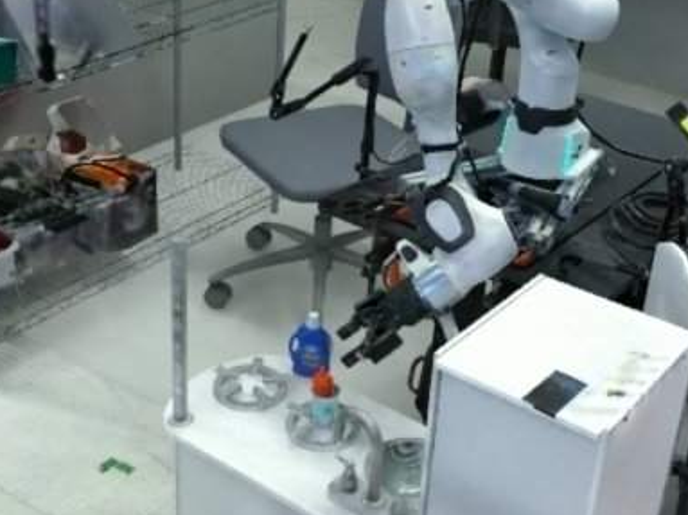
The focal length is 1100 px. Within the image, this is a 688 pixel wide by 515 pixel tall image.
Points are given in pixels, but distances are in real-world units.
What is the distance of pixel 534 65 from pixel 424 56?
417 mm

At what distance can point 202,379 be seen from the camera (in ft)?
6.635

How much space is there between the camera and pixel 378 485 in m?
1.706

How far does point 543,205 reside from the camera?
1977 millimetres

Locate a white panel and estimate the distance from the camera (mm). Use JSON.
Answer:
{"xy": [674, 291], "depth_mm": 1632}

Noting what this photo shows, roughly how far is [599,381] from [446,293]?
39.2cm

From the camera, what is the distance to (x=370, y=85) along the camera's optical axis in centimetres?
214.6

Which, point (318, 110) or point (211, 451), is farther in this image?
point (318, 110)

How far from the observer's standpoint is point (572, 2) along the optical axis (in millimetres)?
1911

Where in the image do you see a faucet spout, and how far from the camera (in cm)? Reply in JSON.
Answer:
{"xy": [338, 426], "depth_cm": 172.0}

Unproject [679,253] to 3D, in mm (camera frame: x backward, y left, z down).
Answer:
(-1617, -503, -5)

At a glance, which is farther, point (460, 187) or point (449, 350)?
point (460, 187)

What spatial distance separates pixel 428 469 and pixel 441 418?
0.086m

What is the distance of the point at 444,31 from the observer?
5.586ft

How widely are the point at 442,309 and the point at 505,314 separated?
23.8cm

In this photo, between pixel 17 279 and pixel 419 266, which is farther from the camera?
pixel 17 279

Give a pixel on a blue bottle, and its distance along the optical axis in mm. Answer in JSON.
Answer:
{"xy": [311, 359], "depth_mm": 2013}

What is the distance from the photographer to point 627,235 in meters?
2.066

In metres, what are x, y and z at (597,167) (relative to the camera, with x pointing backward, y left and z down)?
(-2.273, -0.530, -0.188)

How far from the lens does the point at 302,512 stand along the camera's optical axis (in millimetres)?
1735
